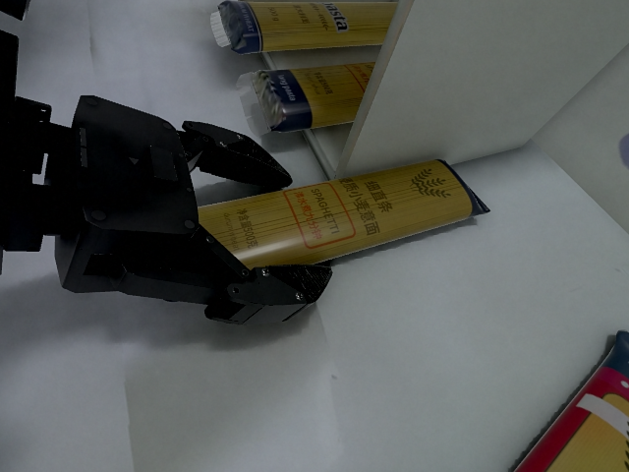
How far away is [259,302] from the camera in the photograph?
15.5cm

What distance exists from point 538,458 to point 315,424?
136mm

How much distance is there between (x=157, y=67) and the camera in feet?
1.109

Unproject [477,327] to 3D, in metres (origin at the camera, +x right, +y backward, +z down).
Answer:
(0.128, -0.244, 0.073)

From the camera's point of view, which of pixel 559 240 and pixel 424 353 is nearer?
pixel 424 353

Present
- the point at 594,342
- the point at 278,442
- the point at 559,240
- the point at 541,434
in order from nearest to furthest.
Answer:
1. the point at 278,442
2. the point at 541,434
3. the point at 594,342
4. the point at 559,240

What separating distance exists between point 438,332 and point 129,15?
1.665 feet

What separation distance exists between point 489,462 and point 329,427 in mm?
105

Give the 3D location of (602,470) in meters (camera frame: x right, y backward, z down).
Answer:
(0.170, -0.185, 0.139)

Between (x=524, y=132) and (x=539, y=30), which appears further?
(x=524, y=132)

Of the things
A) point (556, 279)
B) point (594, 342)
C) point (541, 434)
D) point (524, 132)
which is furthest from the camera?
point (524, 132)

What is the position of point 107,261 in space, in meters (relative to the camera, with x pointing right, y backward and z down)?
(-0.097, -0.138, 0.012)

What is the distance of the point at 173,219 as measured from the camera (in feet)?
0.434

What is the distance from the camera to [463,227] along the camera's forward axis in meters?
0.295

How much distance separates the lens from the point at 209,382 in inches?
7.56

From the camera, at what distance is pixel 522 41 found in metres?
0.218

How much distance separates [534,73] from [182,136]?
0.925 ft

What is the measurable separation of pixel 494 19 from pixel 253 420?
0.288 m

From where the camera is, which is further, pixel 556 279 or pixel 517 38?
pixel 556 279

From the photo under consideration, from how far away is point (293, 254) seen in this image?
0.219 metres

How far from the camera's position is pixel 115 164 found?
0.129 meters

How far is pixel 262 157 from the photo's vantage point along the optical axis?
0.241 m

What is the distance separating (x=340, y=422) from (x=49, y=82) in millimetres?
409
